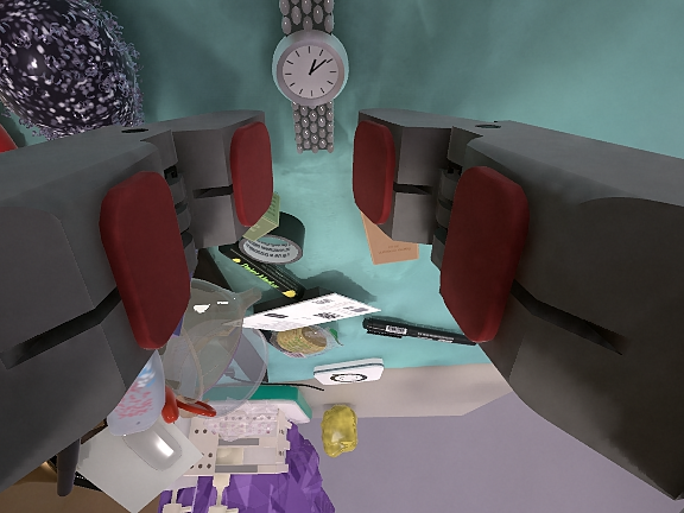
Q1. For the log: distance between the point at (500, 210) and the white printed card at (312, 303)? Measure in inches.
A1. It's about 8.1 inches.

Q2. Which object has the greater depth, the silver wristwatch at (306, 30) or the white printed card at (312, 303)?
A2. The white printed card is further away.

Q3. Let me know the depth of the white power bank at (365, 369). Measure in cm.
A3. Estimated at 47.1 centimeters.

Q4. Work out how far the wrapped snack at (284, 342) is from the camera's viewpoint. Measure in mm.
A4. Estimated at 338 millimeters.

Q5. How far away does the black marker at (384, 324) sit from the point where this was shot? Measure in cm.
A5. The black marker at (384, 324) sits about 33.9 centimeters away.

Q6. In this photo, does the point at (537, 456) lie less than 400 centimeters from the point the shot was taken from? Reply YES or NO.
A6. YES.

